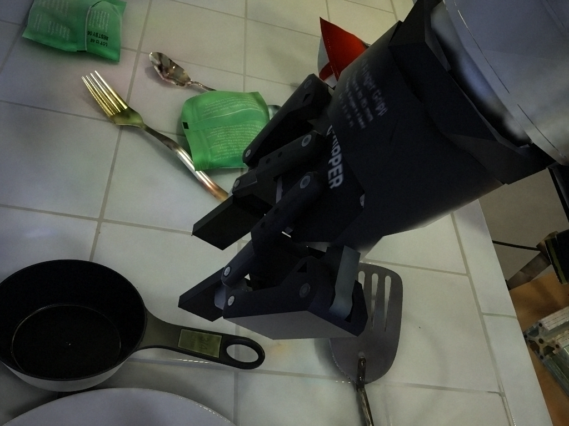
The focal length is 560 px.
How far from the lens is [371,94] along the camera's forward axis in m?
0.188

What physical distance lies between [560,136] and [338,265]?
86mm

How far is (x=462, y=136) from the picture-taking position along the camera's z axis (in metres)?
0.176

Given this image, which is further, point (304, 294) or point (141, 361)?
point (141, 361)

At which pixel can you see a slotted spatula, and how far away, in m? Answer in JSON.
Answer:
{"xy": [379, 349], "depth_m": 0.423}

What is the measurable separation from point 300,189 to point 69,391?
22.0 centimetres

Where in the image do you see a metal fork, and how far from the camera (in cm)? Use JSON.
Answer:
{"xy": [127, 117], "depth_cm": 50.6}

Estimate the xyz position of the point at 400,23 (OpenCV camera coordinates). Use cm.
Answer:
(4.3, -7.1, 20.7)

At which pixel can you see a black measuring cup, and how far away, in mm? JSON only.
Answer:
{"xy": [62, 330], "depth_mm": 369}

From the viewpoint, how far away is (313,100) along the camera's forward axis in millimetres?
268

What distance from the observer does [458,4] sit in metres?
0.162

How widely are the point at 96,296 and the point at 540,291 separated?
0.560m

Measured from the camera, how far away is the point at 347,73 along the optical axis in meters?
0.220

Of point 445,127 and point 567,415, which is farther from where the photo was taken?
point 567,415

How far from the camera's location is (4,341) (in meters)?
0.346

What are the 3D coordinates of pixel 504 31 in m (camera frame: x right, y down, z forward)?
(0.061, -0.051, 0.155)

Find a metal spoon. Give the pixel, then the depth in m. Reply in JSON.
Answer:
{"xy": [159, 61], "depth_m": 0.555}

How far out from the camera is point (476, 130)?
174 mm

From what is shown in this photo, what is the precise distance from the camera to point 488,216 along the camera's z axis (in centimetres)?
201.4

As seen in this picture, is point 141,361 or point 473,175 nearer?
point 473,175

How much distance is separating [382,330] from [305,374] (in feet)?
0.232
